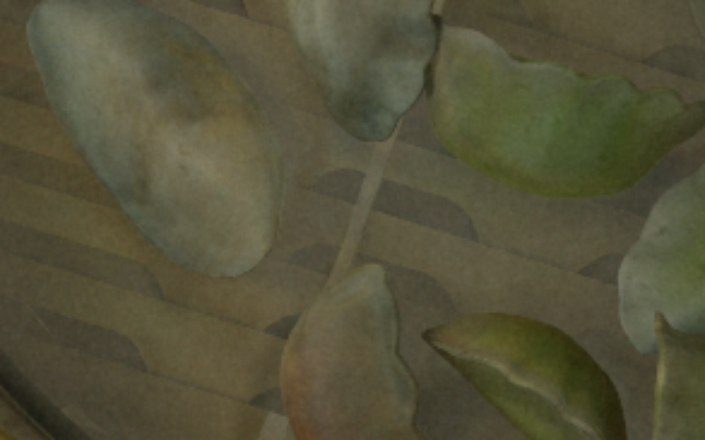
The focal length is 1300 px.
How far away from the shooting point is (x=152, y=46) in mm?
222

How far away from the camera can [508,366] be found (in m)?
0.214

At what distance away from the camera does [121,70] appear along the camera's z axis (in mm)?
219

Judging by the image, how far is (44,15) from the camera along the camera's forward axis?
0.720ft

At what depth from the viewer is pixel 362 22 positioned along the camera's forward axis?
0.223 metres

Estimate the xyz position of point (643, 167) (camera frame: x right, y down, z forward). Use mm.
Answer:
(51, -9, 227)

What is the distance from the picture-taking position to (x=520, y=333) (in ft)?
0.732

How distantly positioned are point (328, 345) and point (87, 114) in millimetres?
58

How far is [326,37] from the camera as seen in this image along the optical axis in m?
0.222

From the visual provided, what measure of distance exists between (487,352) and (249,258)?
0.043 metres

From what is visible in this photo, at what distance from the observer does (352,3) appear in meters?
0.222

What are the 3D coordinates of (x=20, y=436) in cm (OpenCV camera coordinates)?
(-5.4, 3.5, 21.2)

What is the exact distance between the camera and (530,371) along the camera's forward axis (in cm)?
21.7

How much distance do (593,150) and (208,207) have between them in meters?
0.066

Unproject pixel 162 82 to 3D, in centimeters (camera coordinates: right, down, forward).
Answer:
(-3.2, -2.3, 22.0)

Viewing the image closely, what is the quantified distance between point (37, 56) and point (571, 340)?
0.104 m
